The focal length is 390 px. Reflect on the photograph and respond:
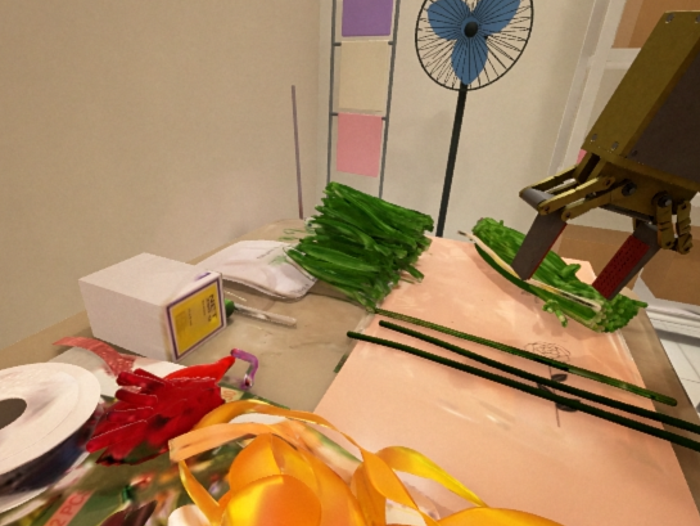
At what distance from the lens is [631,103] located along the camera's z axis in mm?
279

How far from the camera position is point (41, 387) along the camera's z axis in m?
0.272

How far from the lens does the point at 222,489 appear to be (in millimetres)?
251

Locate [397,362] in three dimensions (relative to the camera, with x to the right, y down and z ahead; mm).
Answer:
(47, 101, 390)

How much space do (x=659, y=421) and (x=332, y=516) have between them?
29.1 centimetres

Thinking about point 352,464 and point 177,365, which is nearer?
point 352,464

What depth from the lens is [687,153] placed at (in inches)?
11.18

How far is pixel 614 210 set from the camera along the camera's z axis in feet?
1.023

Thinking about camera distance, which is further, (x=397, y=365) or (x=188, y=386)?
(x=397, y=365)

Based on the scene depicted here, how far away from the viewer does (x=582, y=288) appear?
0.456 m

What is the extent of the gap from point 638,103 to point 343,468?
322 millimetres

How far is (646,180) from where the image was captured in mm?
301

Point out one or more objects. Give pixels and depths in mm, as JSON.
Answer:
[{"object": "small white box", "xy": [179, 299], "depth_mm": 355}, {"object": "dark green stem", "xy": [398, 328], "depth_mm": 435}]

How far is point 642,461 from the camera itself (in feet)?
0.966

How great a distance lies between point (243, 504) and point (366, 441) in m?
0.124

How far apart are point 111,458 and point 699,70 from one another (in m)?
0.439

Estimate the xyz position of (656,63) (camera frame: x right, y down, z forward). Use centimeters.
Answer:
(20.1, -13.0, 26.7)

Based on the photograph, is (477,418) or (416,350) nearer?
(477,418)
